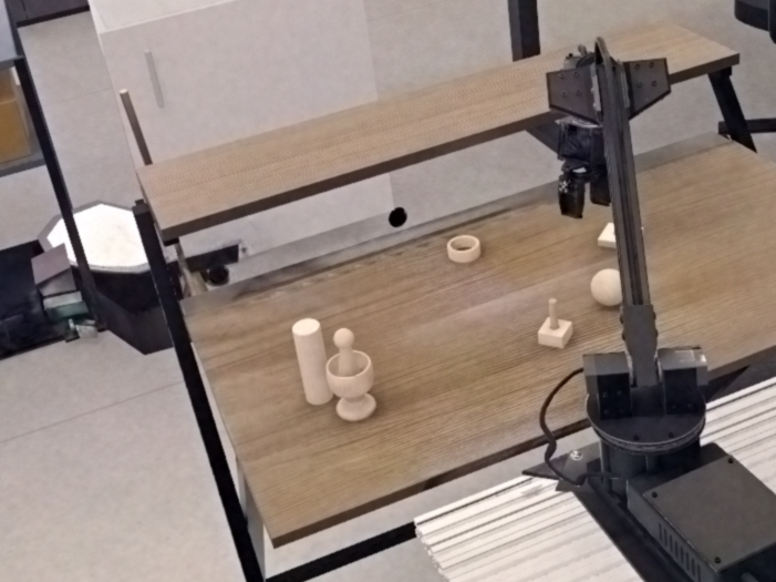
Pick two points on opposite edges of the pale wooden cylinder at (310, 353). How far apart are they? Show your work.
True span ≈ 9.5 cm
Endpoints: (304, 319), (321, 404)
Apparent span = sqrt((321 - 304)^2 + (404 - 319)^2) = 87 px
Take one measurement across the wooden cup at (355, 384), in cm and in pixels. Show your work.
True span ≈ 4.3 cm
Endpoints: (331, 390), (372, 381)
Apparent span = sqrt((372 - 331)^2 + (390 - 381)^2) = 42 px
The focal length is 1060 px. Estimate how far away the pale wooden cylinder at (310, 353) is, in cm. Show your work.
Depth = focal length * true span / apparent span = 1060 * 9.5 / 87 = 115.7 cm
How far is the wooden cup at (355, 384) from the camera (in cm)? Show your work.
Depth = focal length * true span / apparent span = 1060 * 4.3 / 42 = 108.5 cm
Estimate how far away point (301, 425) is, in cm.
109.2
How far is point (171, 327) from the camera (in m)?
1.285
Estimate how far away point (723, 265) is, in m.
1.235
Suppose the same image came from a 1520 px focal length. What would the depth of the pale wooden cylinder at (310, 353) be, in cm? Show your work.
Depth = focal length * true span / apparent span = 1520 * 9.5 / 87 = 166.0 cm
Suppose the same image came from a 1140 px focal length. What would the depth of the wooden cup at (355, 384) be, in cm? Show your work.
Depth = focal length * true span / apparent span = 1140 * 4.3 / 42 = 116.7 cm
